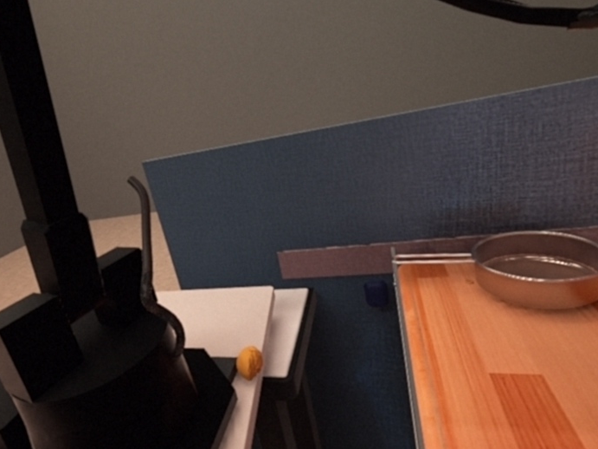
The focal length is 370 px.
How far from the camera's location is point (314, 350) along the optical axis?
529 mm

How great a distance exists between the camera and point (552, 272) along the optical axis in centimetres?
38.5

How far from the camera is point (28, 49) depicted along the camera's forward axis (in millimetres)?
160

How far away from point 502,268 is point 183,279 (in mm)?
392

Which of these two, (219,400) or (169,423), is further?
(219,400)

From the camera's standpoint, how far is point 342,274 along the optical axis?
1.556ft

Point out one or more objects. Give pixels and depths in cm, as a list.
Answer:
- silver metal pan (541, 258): 40.9 cm

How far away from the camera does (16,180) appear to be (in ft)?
0.592

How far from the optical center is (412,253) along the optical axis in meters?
0.450

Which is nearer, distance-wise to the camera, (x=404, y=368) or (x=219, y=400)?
(x=219, y=400)

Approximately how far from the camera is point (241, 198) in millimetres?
460

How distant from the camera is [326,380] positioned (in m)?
0.544

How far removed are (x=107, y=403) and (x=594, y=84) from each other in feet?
1.533

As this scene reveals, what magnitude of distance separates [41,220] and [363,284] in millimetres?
365

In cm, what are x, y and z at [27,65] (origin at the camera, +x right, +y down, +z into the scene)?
(-13.2, -7.7, 16.0)

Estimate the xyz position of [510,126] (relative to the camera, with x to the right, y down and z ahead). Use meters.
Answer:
(0.203, -0.096, 0.390)

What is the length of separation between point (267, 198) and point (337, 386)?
11.57 inches

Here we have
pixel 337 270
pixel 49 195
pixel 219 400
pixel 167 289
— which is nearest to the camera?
pixel 49 195
